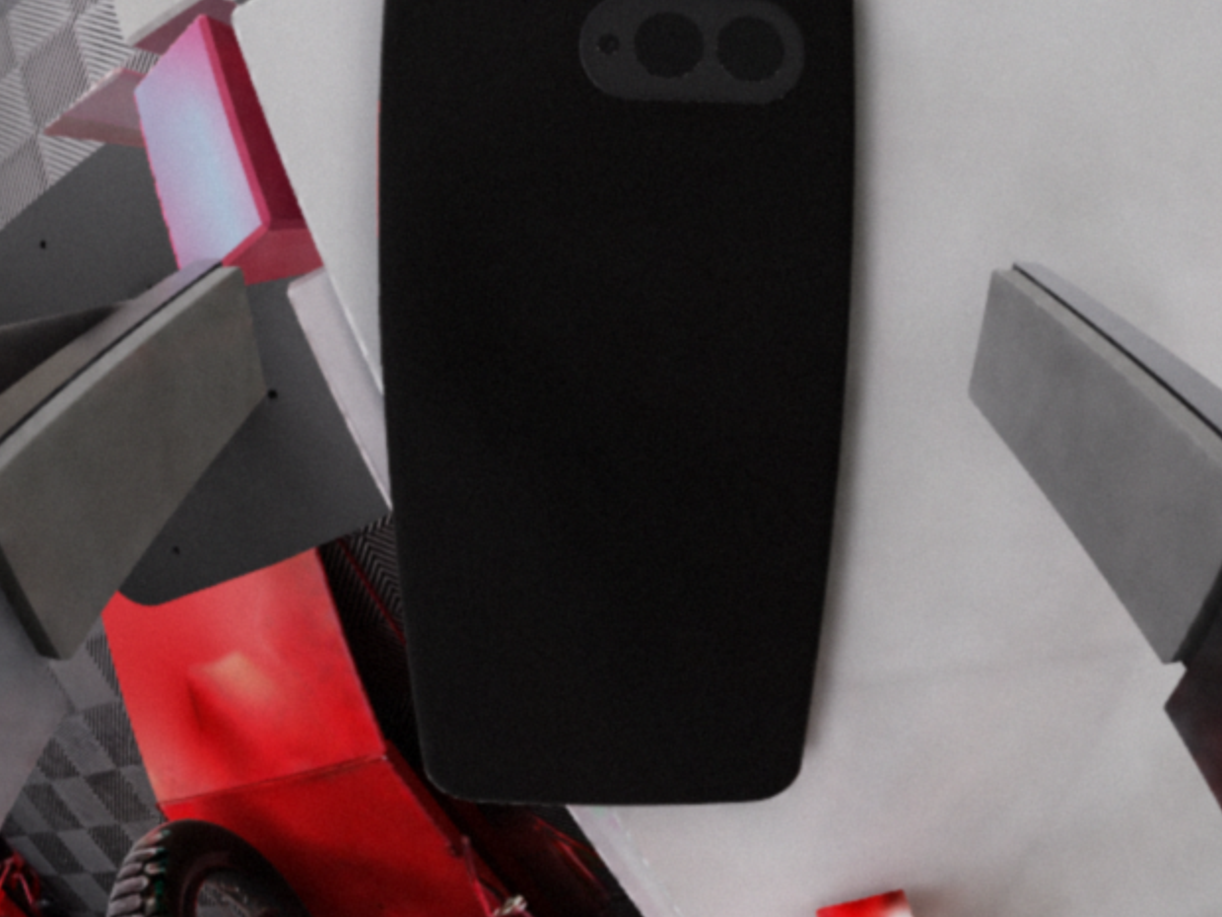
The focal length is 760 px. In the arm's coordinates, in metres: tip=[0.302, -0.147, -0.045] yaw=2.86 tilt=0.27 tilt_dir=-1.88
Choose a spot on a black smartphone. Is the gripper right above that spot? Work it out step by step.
Black smartphone: pixel (539, 217)
Going straight down, the gripper lands at: (615, 300)
Error right in the picture ≈ -0.012 m
Error up in the picture ≈ 0.013 m
Picture right, in the arm's axes = (cos(yaw), sin(yaw)) = (cos(2.86), sin(2.86)) = (-0.961, 0.278)
Picture up, in the arm's axes = (-sin(yaw), cos(yaw)) = (-0.278, -0.961)
Move = error right * picture right + error up * picture up = -0.012 * (-0.961, 0.278) + 0.013 * (-0.278, -0.961) = (0.008, -0.016) m
Target = tip + move = (0.302, -0.147) + (0.008, -0.016) = (0.310, -0.163) m
Length of the move = sqrt(0.008^2 + (-0.016)^2) = 0.018 m
Lined up (within 0.02 m)? 0.018 < 0.02, so yes
